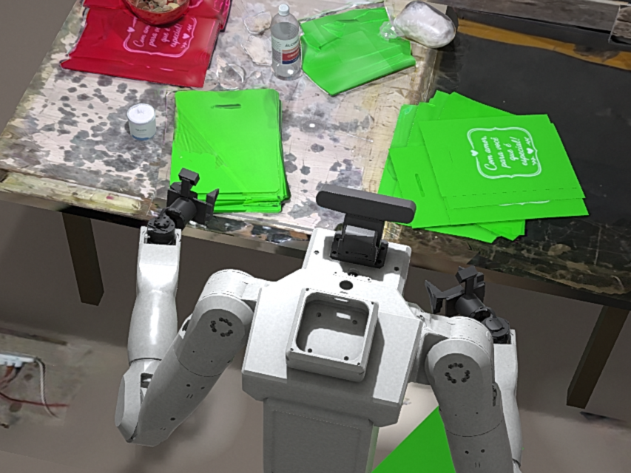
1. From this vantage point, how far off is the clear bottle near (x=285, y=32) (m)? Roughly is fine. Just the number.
3.2
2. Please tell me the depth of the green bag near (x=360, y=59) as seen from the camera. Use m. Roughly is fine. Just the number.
3.4
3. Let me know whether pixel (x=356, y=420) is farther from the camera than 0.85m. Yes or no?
yes
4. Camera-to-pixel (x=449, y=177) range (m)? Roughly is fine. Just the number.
3.1
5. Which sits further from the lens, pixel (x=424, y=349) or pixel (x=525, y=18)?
pixel (x=525, y=18)
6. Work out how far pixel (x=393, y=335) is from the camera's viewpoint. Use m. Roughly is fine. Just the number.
1.8
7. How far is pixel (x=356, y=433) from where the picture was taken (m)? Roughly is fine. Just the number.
1.8
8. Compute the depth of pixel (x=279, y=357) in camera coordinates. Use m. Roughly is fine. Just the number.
1.8
